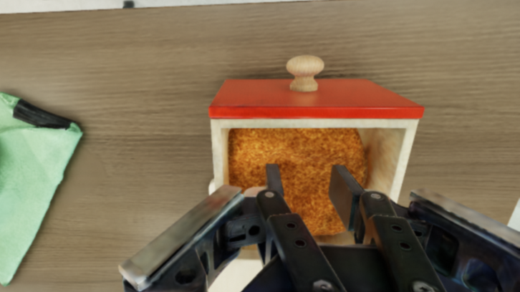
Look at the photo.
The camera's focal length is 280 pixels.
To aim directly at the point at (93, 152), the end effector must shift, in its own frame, down.
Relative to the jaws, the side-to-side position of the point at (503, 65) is 16.9 cm right.
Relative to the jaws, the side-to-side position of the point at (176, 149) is 10.5 cm left.
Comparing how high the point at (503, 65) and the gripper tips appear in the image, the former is higher.
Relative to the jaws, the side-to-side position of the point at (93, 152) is 18.8 cm left.
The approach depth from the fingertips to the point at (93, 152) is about 9.5 cm.
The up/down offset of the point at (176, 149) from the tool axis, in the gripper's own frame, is 1.8 cm down.
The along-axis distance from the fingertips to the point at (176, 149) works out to 9.4 cm.
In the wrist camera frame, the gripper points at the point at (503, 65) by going up.
